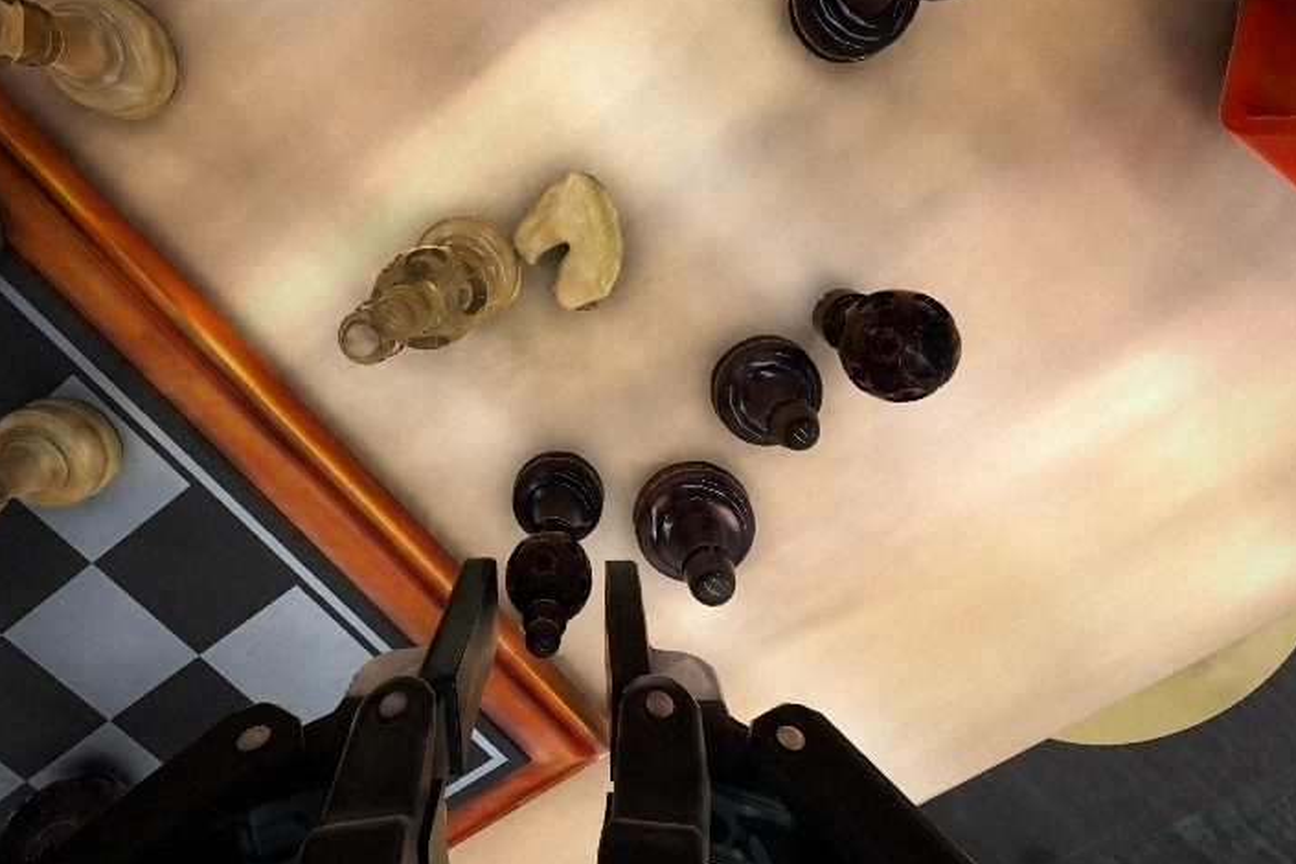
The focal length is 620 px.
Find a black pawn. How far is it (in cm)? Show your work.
Position in the image: (703, 506)
Opposite edges: (644, 485), (744, 559)
Apparent size = sqrt((744 - 644)^2 + (559 - 485)^2) = 124 px
Physical size: about 3.7 cm
Depth = focal length * physical size / apparent size = 620 * 3.7 / 124 = 18.5 cm
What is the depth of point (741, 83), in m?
0.158
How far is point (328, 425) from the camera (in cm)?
18.3
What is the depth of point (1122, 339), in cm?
17.7
